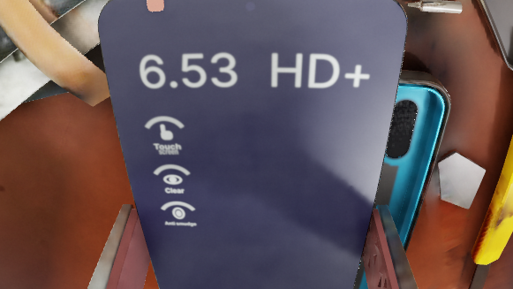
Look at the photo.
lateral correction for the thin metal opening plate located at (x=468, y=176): Right.
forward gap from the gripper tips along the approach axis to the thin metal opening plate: 3.4cm.
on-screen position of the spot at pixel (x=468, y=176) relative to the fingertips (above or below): Above.
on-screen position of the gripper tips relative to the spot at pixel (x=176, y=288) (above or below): Above.
